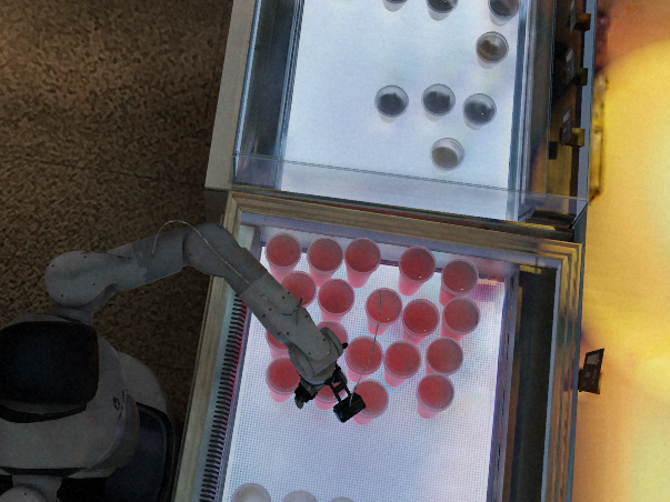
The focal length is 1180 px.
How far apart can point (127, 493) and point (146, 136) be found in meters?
1.20

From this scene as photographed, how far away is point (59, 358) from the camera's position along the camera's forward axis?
79.42 inches

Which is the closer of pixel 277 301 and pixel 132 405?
pixel 277 301

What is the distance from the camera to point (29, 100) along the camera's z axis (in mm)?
3794

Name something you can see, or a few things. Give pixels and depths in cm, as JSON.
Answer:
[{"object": "red cup", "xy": [443, 352], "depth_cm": 280.0}]

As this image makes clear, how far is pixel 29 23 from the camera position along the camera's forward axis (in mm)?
3891

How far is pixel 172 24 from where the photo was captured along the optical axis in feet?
12.89

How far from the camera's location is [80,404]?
6.790 ft

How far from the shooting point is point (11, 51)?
3.85 metres

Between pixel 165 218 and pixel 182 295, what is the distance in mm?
263

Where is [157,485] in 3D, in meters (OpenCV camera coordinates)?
(-0.473, 0.625, 3.132)

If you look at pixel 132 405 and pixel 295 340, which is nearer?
pixel 295 340

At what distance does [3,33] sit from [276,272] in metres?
1.54

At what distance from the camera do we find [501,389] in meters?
2.97

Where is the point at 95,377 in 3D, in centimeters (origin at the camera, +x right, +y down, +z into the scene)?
(-41.9, 22.0, 205.5)

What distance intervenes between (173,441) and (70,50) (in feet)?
4.69

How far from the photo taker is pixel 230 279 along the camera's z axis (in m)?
2.46
